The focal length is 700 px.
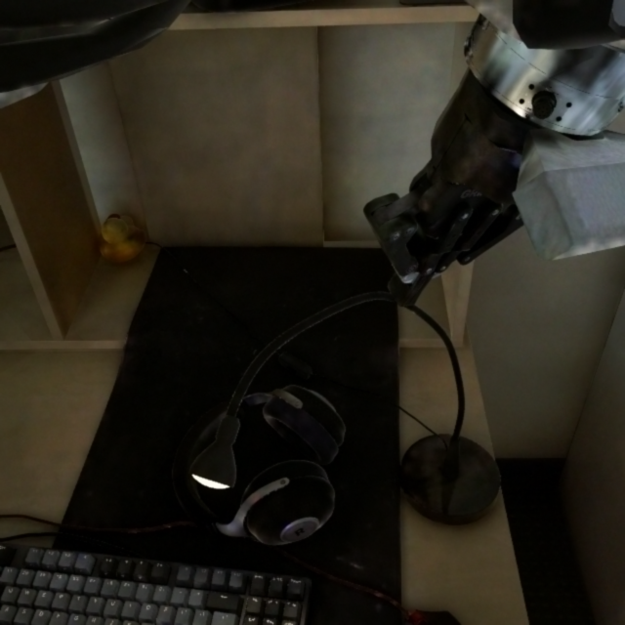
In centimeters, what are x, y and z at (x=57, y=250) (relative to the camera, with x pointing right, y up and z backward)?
(-37.7, 9.1, -103.4)

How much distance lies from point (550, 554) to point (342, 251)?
0.894m

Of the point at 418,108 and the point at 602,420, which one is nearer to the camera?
the point at 418,108

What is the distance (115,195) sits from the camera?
3.971 ft

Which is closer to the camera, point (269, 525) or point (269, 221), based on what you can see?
point (269, 525)

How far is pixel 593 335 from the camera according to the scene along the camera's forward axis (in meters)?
1.400

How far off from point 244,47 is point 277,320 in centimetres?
39.5

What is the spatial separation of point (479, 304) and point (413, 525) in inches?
24.69

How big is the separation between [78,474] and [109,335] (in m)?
0.240

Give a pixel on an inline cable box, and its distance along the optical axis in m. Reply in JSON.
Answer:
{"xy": [289, 363], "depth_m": 0.987}

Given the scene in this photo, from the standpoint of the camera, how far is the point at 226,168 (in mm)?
1112

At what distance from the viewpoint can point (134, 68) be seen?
100.9cm

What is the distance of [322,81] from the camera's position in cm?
106.6

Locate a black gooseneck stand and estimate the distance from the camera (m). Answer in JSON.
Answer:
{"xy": [465, 500], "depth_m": 0.821}

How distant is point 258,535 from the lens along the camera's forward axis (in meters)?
0.762

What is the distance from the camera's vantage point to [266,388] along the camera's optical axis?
988 millimetres

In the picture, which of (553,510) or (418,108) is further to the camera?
(553,510)

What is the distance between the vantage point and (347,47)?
1030 mm

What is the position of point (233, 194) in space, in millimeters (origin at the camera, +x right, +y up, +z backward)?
(-128, 192, -1144)
